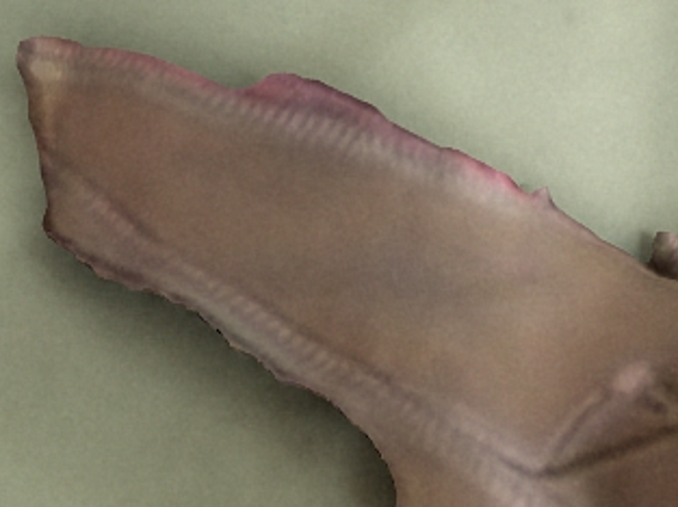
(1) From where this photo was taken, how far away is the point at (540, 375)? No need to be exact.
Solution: Approximately 7 in
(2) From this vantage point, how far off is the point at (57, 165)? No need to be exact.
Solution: Approximately 8 in
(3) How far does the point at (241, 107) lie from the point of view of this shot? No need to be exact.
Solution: Approximately 7 in
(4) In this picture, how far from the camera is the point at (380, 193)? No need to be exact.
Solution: Approximately 7 in
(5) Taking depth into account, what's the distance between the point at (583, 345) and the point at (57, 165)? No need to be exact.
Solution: Approximately 3 in
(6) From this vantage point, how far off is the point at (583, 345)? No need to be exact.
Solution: Approximately 7 in
